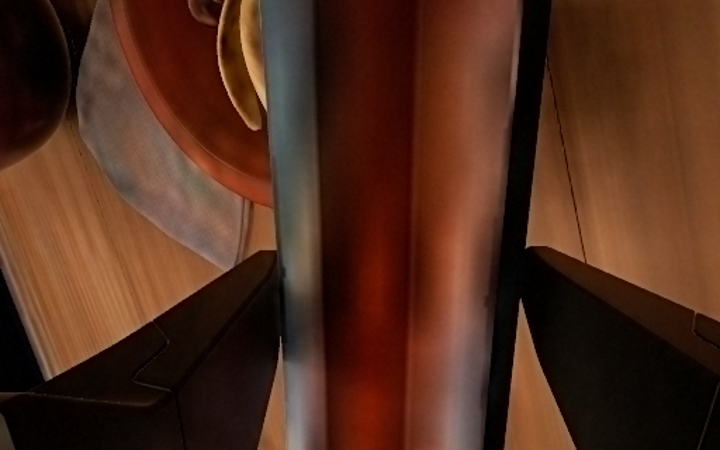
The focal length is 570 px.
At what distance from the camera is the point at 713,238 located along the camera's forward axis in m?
0.203

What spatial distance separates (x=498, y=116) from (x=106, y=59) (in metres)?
0.309

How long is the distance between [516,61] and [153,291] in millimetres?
358

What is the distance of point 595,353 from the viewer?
0.081 m

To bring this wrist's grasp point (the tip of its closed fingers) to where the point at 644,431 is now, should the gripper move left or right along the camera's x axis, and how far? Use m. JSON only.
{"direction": "right", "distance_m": 0.029}

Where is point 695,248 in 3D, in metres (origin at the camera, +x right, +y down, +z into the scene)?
(0.121, 0.008, 0.207)

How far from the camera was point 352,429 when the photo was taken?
10.1cm

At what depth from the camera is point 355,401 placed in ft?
0.324

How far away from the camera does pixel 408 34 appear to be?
7.5 cm

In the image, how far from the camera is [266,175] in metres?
0.219

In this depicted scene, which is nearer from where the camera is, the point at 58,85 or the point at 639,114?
the point at 639,114

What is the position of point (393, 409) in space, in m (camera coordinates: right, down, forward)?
(0.006, 0.031, 0.097)

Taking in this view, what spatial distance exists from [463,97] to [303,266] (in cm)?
3.7

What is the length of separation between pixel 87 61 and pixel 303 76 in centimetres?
30.1

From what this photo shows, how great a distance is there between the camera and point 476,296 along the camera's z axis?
0.280ft

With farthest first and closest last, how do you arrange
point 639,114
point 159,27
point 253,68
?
point 159,27 → point 639,114 → point 253,68

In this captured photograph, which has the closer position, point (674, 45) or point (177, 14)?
point (674, 45)

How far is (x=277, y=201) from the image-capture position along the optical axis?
0.295 ft

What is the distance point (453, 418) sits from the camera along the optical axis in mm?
94

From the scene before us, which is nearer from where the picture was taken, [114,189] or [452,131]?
[452,131]

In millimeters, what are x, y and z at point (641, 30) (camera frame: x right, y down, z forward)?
(96, -66, 194)

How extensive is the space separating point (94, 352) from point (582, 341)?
45.0cm

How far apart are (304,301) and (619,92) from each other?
16.0 cm

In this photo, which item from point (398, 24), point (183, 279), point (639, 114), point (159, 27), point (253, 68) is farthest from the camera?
point (183, 279)

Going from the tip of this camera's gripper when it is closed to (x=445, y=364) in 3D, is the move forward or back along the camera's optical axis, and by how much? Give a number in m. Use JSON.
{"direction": "back", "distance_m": 0.019}

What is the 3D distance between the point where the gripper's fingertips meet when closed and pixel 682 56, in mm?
145

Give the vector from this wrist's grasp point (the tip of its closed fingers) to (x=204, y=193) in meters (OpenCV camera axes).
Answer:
(-0.094, -0.027, 0.212)
